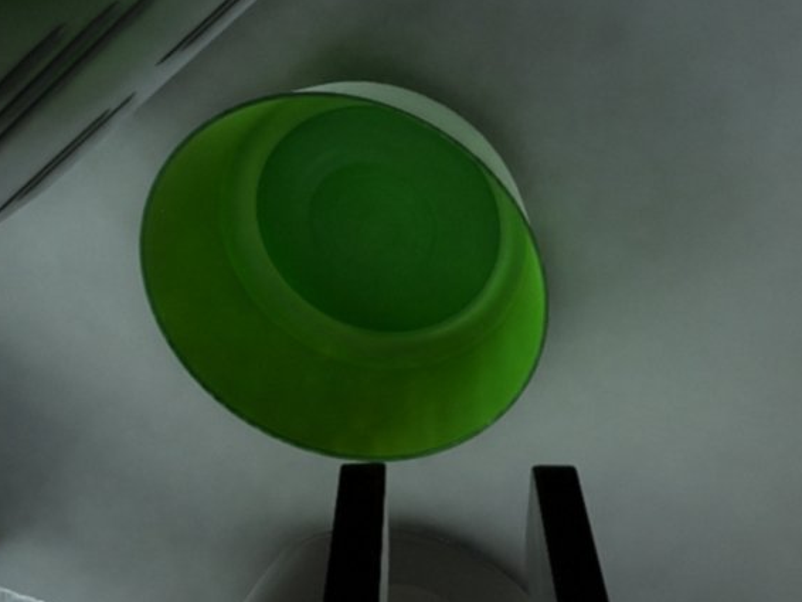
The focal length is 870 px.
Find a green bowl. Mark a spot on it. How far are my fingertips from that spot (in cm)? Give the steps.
Where the fingertips would meet: at (456, 504), depth ~ 13.8 cm
Green bowl: at (357, 227), depth ~ 28.3 cm
Ahead = object depth - fingertip depth = 28.3 - 13.8 = 14.5 cm
Right of the fingertips ~ -2.5 cm
Down from the fingertips ~ -4.7 cm
Distance = sqrt(ahead**2 + right**2 + down**2) = sqrt(14.5**2 + (-2.5)**2 + (-4.7)**2) = 15.4 cm
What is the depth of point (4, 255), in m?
0.323
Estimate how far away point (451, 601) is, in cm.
31.2
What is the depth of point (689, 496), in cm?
31.0
